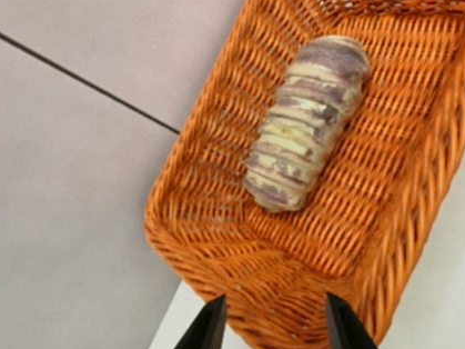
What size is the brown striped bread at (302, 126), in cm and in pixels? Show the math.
Actual size: about 15.0 cm
Edges: (263, 206), (347, 36)
Size in the image = sqrt((347 - 263)^2 + (206 - 36)^2) = 190 px
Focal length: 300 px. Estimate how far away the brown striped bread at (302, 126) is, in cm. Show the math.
Depth = focal length * actual size / size in the image = 300 * 15.0 / 190 = 23.7 cm
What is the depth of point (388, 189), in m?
0.210
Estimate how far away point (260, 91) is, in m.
0.263
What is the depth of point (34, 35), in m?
0.187
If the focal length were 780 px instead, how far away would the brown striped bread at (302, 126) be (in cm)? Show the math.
Depth = focal length * actual size / size in the image = 780 * 15.0 / 190 = 61.6 cm
